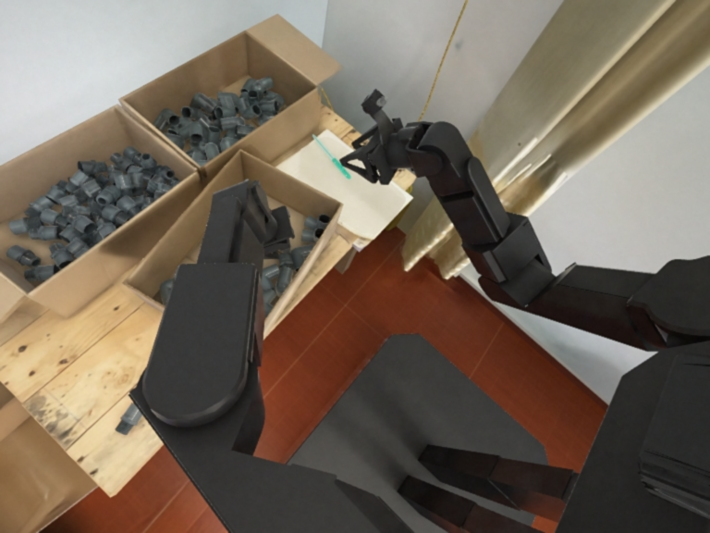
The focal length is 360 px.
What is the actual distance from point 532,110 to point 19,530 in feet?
4.049

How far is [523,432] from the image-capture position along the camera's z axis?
1.066 metres

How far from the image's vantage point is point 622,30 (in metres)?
0.534

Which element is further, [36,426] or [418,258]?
[418,258]

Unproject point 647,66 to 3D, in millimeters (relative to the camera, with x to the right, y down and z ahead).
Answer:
(458, -313, 569)

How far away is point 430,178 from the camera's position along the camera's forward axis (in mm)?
589

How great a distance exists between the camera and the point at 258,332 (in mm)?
382

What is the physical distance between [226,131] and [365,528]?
31.80 inches

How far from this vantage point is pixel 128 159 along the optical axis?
28.57 inches

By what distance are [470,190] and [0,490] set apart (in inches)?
39.47

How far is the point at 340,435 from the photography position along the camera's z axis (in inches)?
37.85

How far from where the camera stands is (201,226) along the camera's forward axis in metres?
0.696

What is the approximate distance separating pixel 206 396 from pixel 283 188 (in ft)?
1.695

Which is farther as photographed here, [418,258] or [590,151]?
[418,258]

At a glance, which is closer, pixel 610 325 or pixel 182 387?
pixel 182 387

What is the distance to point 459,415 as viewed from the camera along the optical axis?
1.047 meters

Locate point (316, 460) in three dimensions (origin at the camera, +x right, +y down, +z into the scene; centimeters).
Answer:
(-9.8, 49.4, 92.7)
